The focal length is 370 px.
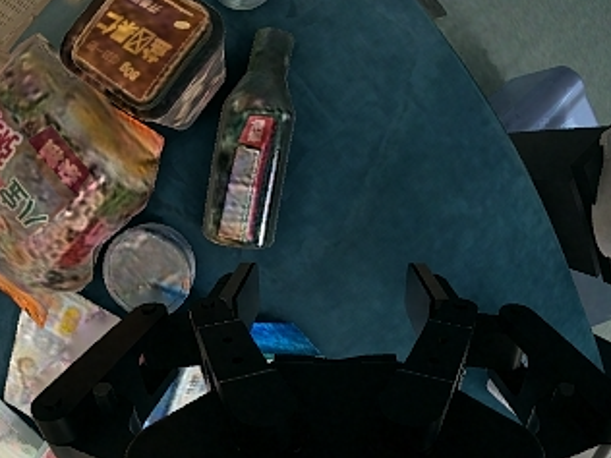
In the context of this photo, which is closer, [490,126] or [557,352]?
[557,352]

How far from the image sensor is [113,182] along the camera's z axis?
0.718 feet

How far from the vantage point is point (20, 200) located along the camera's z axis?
0.190 metres

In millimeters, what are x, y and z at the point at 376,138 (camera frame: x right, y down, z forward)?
(55, -71, 280)

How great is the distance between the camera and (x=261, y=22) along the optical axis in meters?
0.251

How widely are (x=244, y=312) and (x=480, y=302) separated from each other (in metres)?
0.272

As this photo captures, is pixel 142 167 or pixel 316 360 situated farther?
pixel 142 167

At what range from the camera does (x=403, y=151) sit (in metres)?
0.285

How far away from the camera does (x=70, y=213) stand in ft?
0.662

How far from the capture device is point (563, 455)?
54 millimetres

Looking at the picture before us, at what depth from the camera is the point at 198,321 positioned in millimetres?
103

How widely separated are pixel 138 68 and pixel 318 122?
15.6 cm

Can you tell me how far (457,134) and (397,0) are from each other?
127 millimetres

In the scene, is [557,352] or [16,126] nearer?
[557,352]

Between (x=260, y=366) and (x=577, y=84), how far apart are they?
969 mm

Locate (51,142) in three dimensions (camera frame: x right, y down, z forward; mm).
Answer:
(-163, -54, 194)

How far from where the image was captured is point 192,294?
0.277 metres
